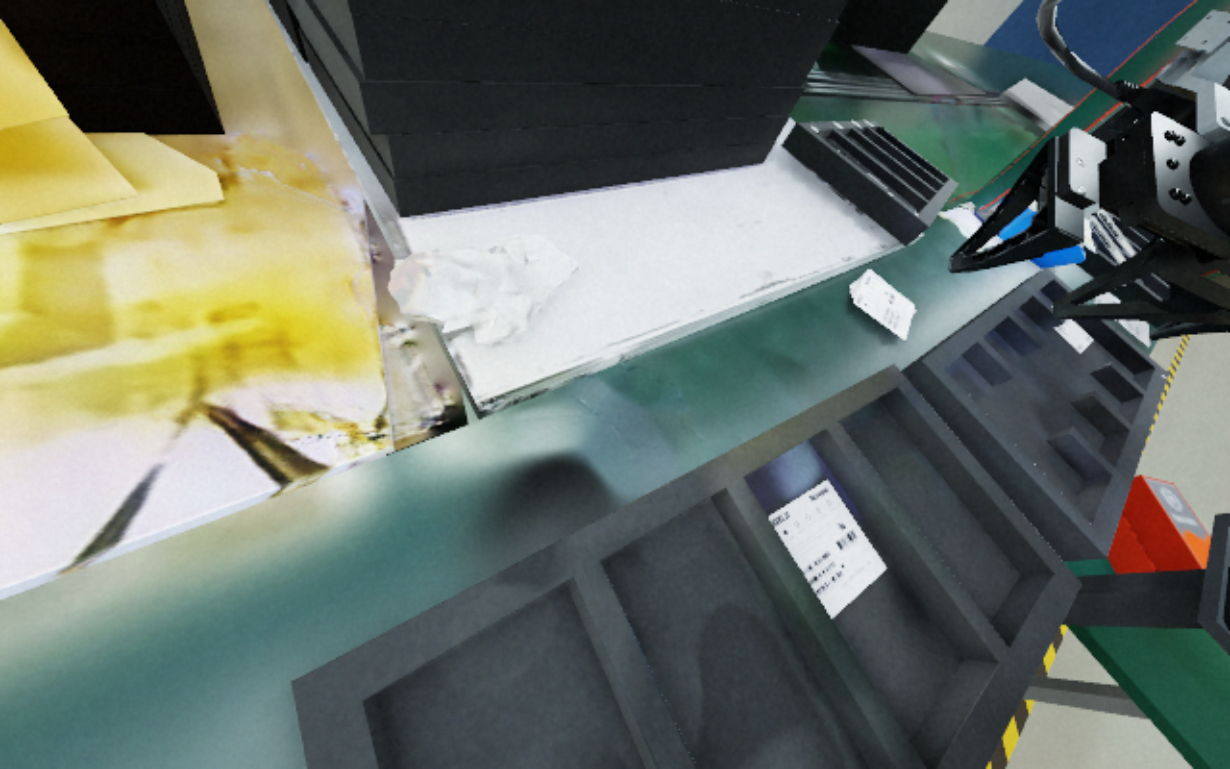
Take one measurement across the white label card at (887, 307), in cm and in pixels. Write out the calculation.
True size: about 7.4 cm
Edge pixels: (859, 286), (910, 324)
Size in the image = sqrt((910 - 859)^2 + (324 - 286)^2) = 64 px
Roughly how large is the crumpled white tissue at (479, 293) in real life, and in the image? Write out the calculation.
True size: about 12.3 cm
Edge pixels: (400, 307), (568, 278)
Size in the image = sqrt((568 - 400)^2 + (307 - 278)^2) = 170 px
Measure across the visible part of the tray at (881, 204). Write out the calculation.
True size: about 21.5 cm
Edge pixels: (816, 123), (935, 218)
Size in the image = sqrt((935 - 816)^2 + (218 - 123)^2) = 152 px
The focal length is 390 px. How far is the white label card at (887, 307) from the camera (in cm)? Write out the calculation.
Depth = focal length * true size / size in the image = 390 * 7.4 / 64 = 45.1 cm
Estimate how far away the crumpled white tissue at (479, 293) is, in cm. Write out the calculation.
Depth = focal length * true size / size in the image = 390 * 12.3 / 170 = 28.2 cm
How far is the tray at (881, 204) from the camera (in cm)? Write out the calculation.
Depth = focal length * true size / size in the image = 390 * 21.5 / 152 = 55.2 cm
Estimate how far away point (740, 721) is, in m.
0.21
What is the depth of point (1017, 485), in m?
0.37
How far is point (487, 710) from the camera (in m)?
0.19
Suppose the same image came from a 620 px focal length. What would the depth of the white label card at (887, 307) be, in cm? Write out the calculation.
Depth = focal length * true size / size in the image = 620 * 7.4 / 64 = 71.7 cm
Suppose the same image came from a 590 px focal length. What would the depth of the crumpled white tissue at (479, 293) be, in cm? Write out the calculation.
Depth = focal length * true size / size in the image = 590 * 12.3 / 170 = 42.7 cm
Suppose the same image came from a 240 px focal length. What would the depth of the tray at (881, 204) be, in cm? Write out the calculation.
Depth = focal length * true size / size in the image = 240 * 21.5 / 152 = 33.9 cm
